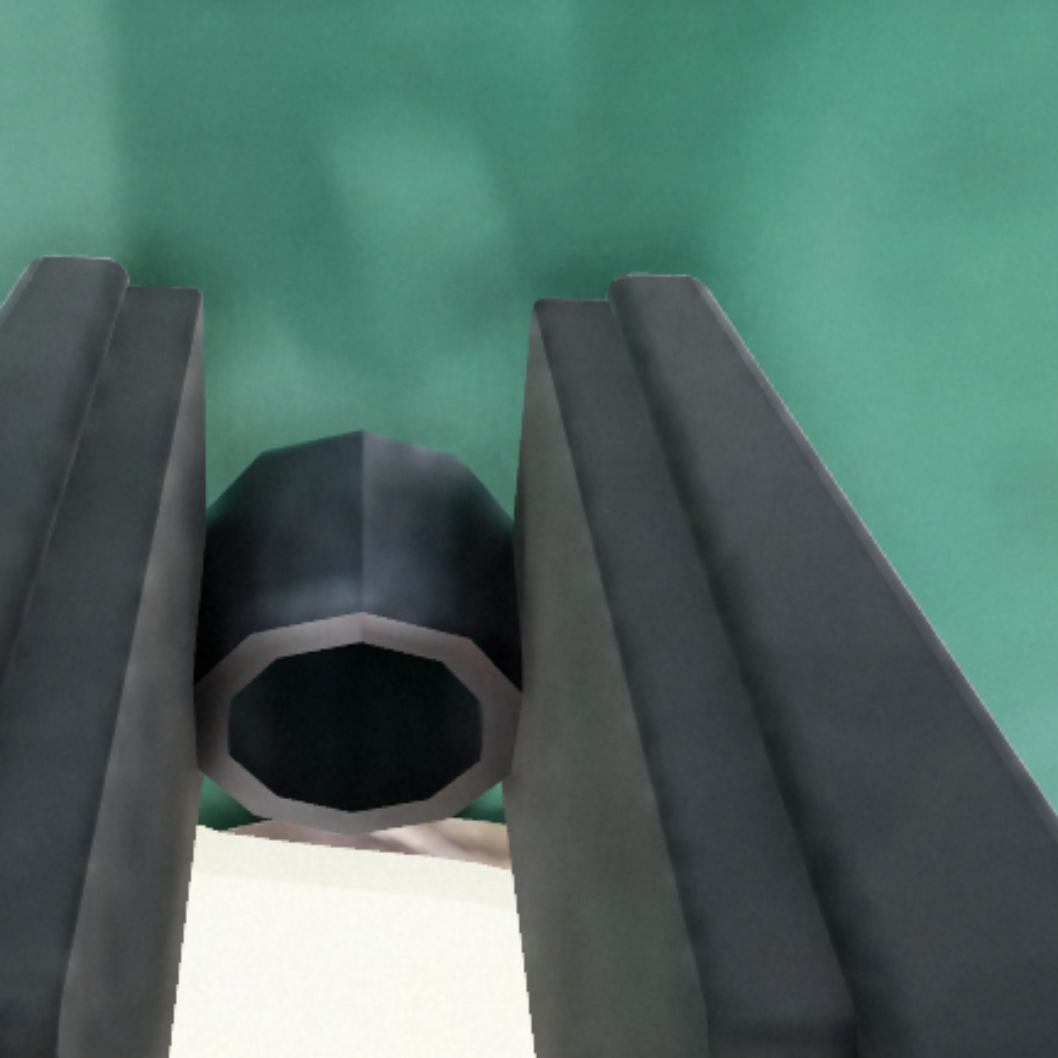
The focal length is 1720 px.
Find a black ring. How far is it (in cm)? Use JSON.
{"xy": [410, 606], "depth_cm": 6.7}
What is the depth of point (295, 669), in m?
0.080
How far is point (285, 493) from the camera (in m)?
0.072
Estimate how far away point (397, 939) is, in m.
0.104
